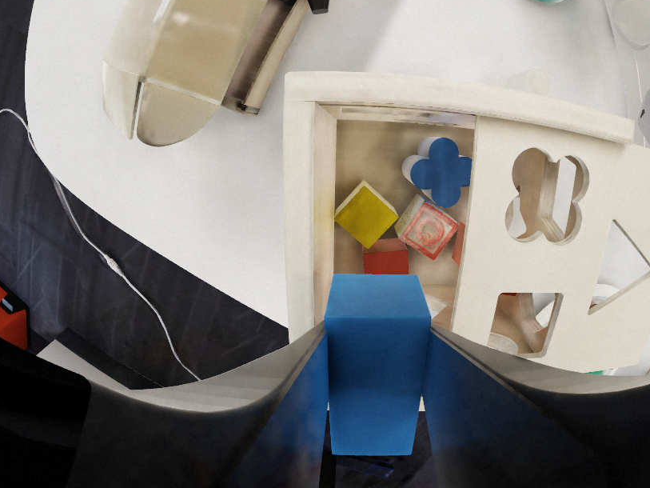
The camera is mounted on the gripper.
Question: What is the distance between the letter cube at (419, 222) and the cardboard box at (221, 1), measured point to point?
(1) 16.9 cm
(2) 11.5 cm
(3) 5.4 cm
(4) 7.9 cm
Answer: (1) 16.9 cm

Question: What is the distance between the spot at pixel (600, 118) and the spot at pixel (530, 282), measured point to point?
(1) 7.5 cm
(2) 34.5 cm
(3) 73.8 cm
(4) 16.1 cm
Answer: (1) 7.5 cm

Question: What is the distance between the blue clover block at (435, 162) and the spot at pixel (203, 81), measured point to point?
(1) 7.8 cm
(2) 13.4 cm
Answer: (2) 13.4 cm

